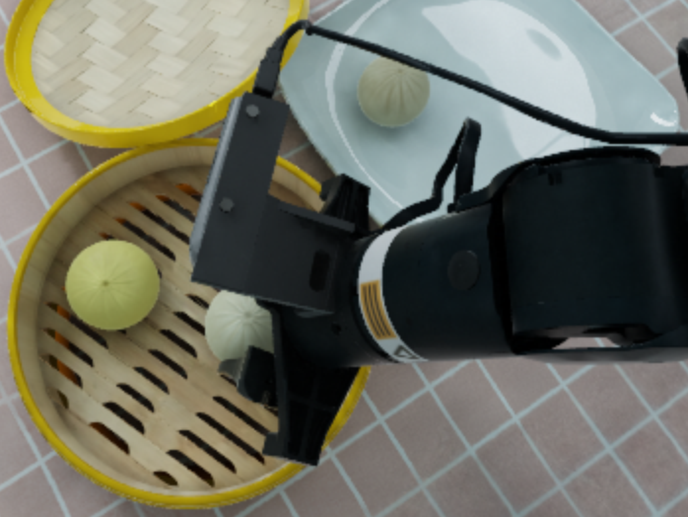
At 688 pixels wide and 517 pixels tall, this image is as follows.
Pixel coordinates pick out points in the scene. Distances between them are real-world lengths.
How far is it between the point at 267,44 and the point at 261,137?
0.19 m

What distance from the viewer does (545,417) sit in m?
0.47

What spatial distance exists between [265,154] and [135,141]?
16.8cm

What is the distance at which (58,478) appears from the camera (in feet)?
1.41

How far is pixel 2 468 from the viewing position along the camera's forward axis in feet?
1.40

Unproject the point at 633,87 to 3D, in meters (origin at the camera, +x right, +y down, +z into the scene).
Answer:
(0.217, -0.129, 0.517)

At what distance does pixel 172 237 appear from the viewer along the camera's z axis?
17.56 inches

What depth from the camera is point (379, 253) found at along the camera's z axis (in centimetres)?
27.2

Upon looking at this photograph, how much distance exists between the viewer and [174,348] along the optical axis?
430 mm

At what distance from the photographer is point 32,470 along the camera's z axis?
429mm

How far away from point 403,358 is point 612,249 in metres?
0.10

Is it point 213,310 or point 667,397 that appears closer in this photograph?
point 213,310

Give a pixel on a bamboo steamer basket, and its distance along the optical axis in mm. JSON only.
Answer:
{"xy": [162, 486], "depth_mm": 411}

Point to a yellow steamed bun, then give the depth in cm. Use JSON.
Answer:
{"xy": [103, 298], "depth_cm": 39.7}

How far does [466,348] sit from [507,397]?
0.788 feet

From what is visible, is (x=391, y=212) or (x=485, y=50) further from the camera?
(x=485, y=50)

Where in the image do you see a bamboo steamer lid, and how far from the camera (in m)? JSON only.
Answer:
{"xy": [127, 48], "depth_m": 0.480}

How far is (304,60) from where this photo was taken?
1.622ft

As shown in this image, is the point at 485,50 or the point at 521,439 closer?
the point at 521,439

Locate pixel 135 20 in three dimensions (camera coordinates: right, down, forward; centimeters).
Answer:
(-15.8, -18.0, 49.2)
